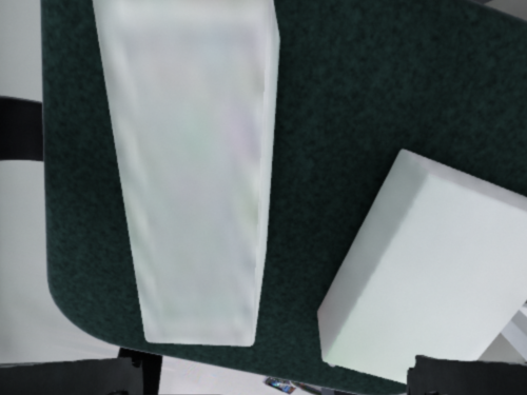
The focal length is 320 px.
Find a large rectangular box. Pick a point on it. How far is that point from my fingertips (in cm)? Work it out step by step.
Where the fingertips would meet: pixel (276, 379), depth ~ 11.1 cm
Large rectangular box: pixel (164, 71), depth ~ 15.1 cm
Forward = object depth - fingertip depth = 15.1 - 11.1 = 4.0 cm
Right of the fingertips ~ -5.3 cm
Down from the fingertips ~ -12.7 cm
Distance = sqrt(forward**2 + right**2 + down**2) = sqrt(4.0**2 + (-5.3)**2 + (-12.7)**2) = 14.3 cm
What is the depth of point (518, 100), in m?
0.29
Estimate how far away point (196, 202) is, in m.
0.18
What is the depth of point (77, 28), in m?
0.27
